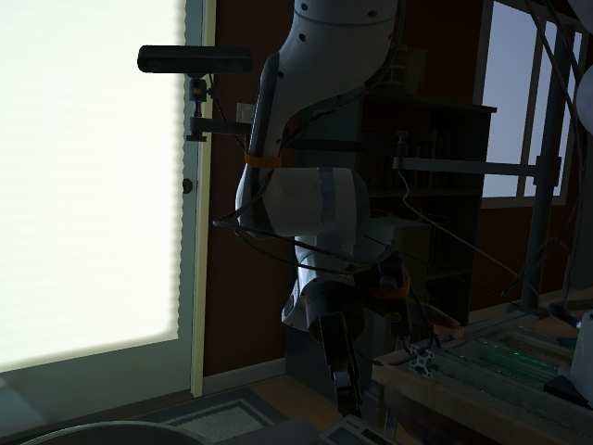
- Which is at a greater distance from the camera, the spot at pixel x=577, y=302 or the spot at pixel x=342, y=90?
- The spot at pixel x=577, y=302.
- Please report the distance between the lens and the spot at pixel x=218, y=375. No need to be exact.
- Approximately 223 cm.
- How far away from the viewer does the spot at pixel x=422, y=297 sit? No need to be exact.
- Approximately 209 cm.
